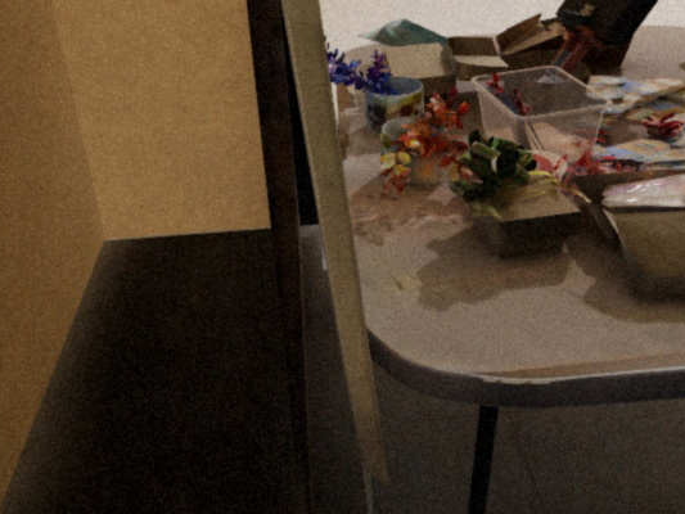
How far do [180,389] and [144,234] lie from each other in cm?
60.0

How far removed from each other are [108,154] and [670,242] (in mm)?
1295

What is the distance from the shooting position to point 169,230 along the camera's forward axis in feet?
6.239

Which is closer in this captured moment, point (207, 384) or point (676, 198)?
point (676, 198)

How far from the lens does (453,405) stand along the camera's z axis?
1.329 metres

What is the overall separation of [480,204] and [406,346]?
0.205 meters

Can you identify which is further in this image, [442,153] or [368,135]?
[368,135]

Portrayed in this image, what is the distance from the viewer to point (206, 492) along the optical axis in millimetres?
1193

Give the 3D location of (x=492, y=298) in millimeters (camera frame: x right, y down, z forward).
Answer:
(154, 43, 833)

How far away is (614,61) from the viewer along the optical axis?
1462 mm

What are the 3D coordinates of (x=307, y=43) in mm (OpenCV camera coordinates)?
(-24, -146, 559)

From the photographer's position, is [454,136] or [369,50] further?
[369,50]

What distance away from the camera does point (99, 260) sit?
181.3cm

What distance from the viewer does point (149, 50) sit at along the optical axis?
169.5 cm

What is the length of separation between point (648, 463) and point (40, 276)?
41.03 inches

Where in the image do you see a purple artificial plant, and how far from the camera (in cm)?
[381,88], 123.8 cm

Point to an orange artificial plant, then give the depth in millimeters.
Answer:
(417,143), 998 millimeters

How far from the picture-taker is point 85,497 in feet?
3.931

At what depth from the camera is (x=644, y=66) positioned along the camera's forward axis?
4.814 ft
